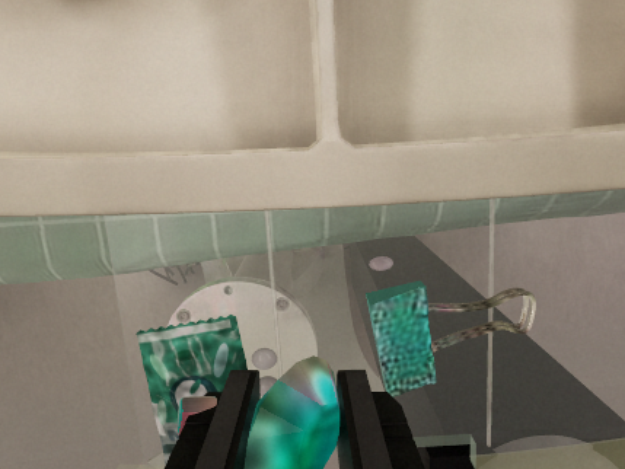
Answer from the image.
In 3D, how far are the fingertips from the teal binder clip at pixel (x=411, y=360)? Tell me briefly. My estimate: 5.4 centimeters.
